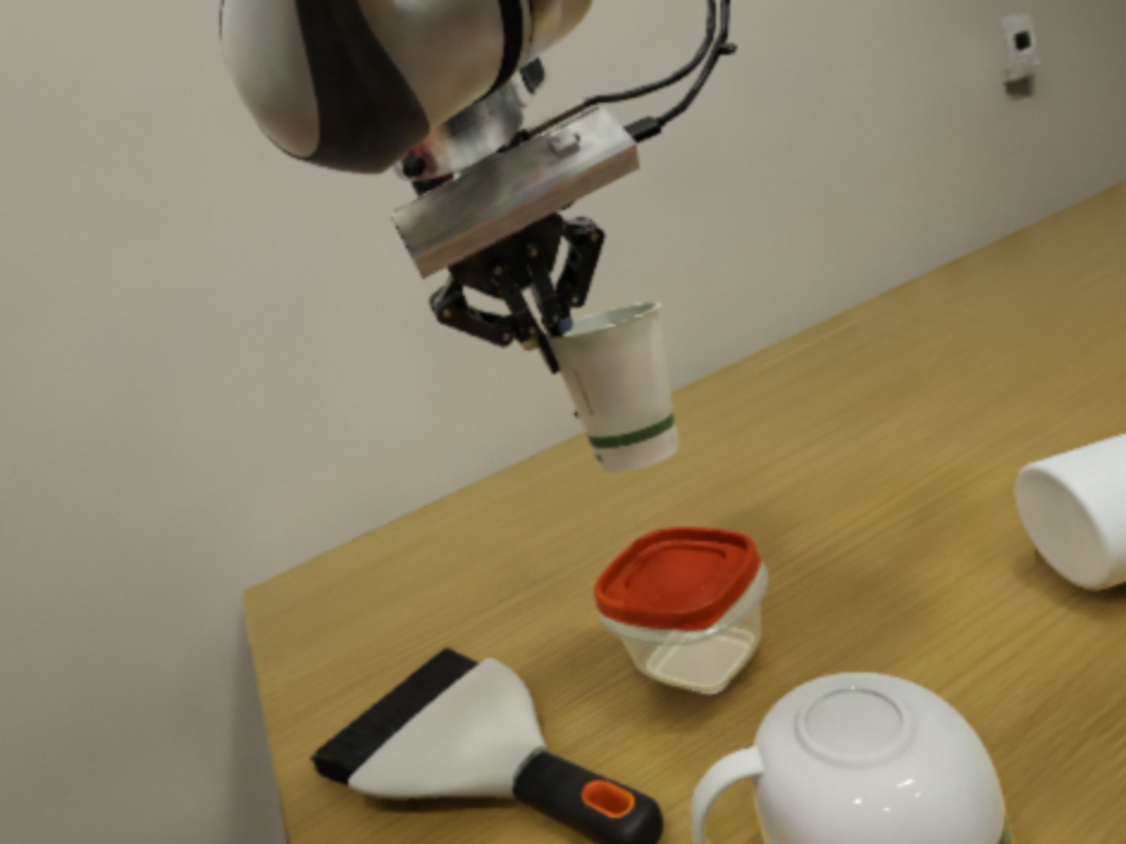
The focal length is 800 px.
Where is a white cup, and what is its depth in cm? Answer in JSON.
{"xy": [614, 356], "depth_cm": 54.8}
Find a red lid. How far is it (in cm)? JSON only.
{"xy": [671, 561], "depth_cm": 61.9}
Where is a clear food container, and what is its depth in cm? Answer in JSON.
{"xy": [712, 656], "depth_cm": 55.3}
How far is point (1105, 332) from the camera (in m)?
0.975
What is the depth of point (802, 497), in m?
0.815
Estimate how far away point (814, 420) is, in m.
0.991
